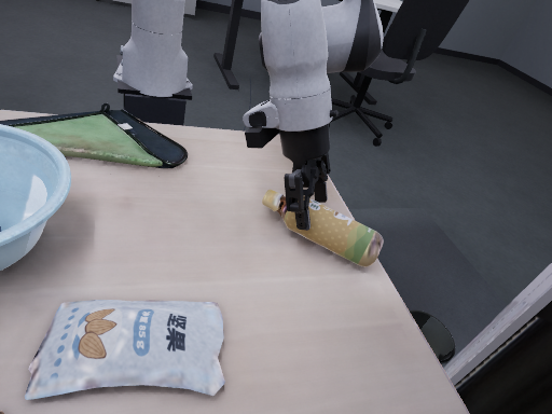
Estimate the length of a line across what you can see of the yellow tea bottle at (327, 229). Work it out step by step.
Actual size ≈ 6.2 cm
Edge pixels: (320, 245), (337, 211)
Size in pixels = √((337 - 320)² + (245 - 211)²) = 38 px
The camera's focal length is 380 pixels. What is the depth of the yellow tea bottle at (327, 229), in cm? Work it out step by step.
Distance from the camera = focal length × actual size / size in pixels = 380 × 6.2 / 38 = 62.0 cm
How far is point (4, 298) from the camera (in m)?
0.446
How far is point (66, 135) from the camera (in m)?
0.678
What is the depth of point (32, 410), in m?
0.369
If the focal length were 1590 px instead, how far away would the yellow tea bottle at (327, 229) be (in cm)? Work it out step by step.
Distance from the camera = focal length × actual size / size in pixels = 1590 × 6.2 / 38 = 259.4 cm
